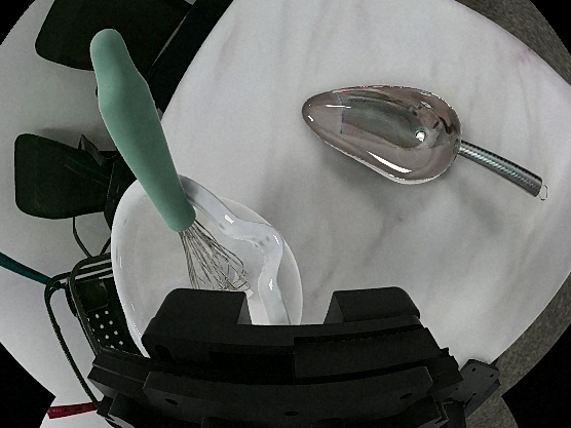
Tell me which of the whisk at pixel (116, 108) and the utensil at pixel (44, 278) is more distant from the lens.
The utensil
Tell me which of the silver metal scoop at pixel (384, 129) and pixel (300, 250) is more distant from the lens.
Pixel (300, 250)
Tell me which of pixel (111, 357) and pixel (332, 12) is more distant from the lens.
Pixel (332, 12)
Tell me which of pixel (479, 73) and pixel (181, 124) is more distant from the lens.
Pixel (181, 124)
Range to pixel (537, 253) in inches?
6.1 in
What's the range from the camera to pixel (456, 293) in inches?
8.2 in
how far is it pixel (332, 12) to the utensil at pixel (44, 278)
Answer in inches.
26.0 in
